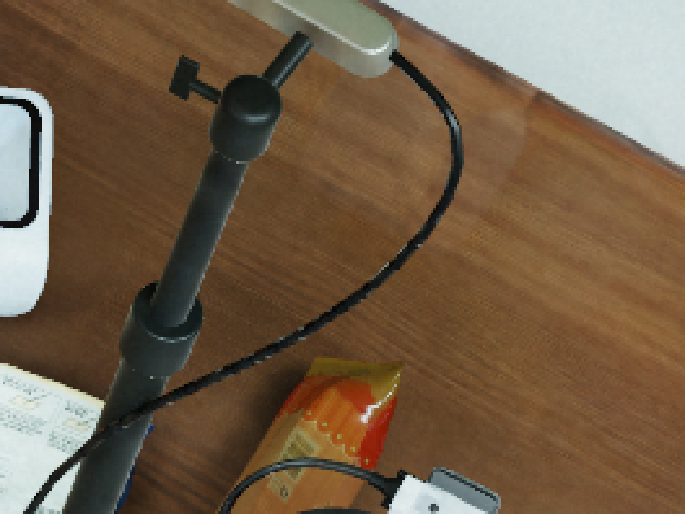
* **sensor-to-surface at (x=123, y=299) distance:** 3.3 meters
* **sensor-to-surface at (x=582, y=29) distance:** 3.4 meters
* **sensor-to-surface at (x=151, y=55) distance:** 3.4 meters
